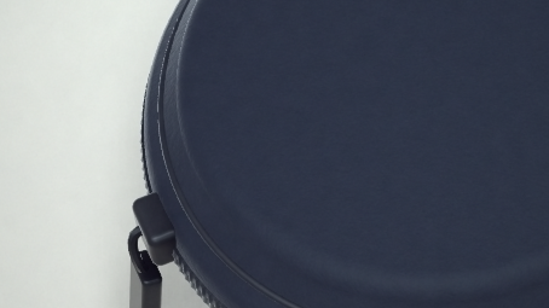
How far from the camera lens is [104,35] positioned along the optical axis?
0.64 metres

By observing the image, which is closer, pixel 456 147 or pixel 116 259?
pixel 456 147

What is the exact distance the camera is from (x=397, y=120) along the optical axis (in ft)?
1.81

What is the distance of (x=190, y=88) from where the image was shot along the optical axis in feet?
1.84

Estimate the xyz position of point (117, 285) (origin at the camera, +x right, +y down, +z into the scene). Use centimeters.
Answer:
(-2.7, 2.3, 60.6)

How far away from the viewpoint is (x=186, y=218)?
0.56 meters

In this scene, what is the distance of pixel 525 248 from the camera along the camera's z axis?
21.20 inches

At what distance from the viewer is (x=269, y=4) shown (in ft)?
1.86

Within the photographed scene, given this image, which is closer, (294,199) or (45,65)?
(294,199)

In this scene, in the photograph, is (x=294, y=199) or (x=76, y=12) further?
(x=76, y=12)

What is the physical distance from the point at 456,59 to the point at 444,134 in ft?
0.05

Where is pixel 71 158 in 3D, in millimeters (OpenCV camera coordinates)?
(-36, 1, 622)

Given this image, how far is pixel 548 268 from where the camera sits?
53.8 centimetres

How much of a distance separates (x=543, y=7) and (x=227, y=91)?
0.05m

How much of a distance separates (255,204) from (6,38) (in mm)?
105

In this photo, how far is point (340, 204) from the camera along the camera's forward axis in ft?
1.79
